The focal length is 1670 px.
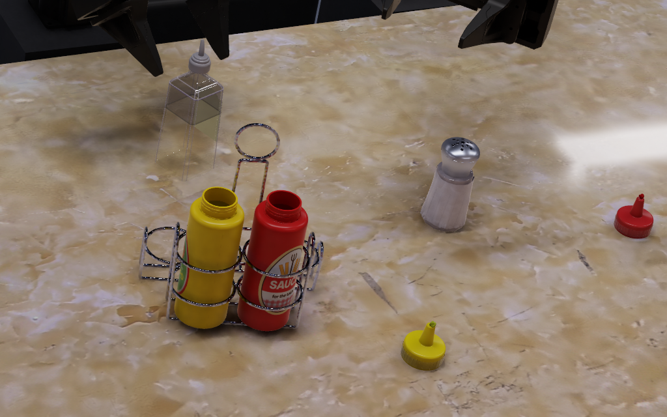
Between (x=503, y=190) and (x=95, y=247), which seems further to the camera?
(x=503, y=190)

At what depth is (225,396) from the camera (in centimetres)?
140.1

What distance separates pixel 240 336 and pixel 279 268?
7.9cm

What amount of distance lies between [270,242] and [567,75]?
0.645 metres

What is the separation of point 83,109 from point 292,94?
0.762 feet

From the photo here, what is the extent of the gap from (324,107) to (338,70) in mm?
82

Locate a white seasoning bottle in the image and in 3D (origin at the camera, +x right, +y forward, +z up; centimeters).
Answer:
(435, 212), at (10.0, 163.7, -0.4)

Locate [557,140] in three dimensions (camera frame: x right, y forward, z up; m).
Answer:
(0.245, 1.823, 0.074)

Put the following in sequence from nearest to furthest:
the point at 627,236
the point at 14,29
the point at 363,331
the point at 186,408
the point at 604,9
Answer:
1. the point at 186,408
2. the point at 363,331
3. the point at 627,236
4. the point at 14,29
5. the point at 604,9

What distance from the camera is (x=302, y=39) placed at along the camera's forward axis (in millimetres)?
1902

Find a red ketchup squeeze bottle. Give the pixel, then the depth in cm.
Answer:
(281, 215), 140.8 cm

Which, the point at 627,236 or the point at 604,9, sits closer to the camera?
the point at 627,236

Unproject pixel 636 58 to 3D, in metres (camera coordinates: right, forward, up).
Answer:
(0.364, 2.005, 0.180)

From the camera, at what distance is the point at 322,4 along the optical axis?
211.7cm

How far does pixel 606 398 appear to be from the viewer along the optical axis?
1.485 metres

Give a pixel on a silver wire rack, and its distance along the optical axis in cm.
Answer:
[309, 266], 144.5 cm

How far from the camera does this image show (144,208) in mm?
1593

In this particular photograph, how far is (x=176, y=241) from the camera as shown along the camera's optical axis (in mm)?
1415

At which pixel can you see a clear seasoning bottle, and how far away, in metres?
(191, 100), 1.588 metres

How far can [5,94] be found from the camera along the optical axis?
170.6 cm

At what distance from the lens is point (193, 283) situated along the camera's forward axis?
143.4cm

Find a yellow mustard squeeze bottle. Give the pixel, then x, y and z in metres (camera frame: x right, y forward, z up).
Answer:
(224,220), at (-0.092, 1.400, -0.010)
